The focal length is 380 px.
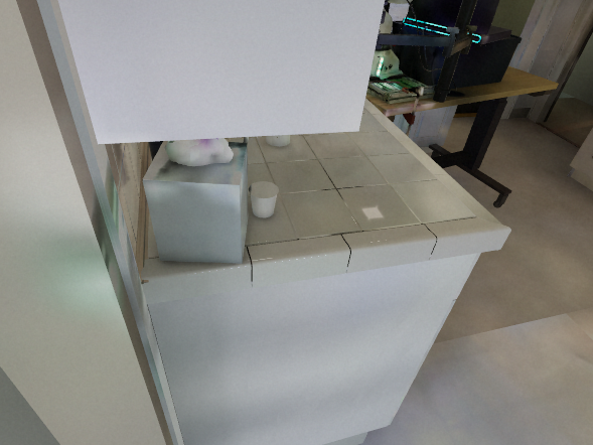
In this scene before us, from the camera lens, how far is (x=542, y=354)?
154.5cm

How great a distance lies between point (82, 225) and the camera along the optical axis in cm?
32.4

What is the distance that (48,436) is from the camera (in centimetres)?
50.8

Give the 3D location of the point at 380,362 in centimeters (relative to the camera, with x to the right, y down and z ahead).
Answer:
(19.9, 33.4, 89.2)

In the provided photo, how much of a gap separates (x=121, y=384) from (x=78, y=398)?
54 mm

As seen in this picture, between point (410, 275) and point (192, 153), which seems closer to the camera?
point (192, 153)

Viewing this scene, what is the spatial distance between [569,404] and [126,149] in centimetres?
170.2

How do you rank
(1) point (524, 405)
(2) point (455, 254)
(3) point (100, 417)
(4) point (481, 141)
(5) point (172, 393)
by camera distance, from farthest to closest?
(4) point (481, 141), (1) point (524, 405), (5) point (172, 393), (2) point (455, 254), (3) point (100, 417)

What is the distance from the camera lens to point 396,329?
814 mm

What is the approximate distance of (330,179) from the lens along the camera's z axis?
29.43 inches

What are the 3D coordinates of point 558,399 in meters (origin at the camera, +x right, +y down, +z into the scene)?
(0.980, 0.661, 1.398)

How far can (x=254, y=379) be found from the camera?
2.552ft

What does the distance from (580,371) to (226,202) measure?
171.6 cm

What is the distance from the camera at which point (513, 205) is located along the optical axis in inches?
94.98

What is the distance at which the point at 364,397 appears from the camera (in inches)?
39.12

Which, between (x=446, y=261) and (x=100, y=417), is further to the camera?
(x=446, y=261)

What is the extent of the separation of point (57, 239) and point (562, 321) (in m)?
2.01
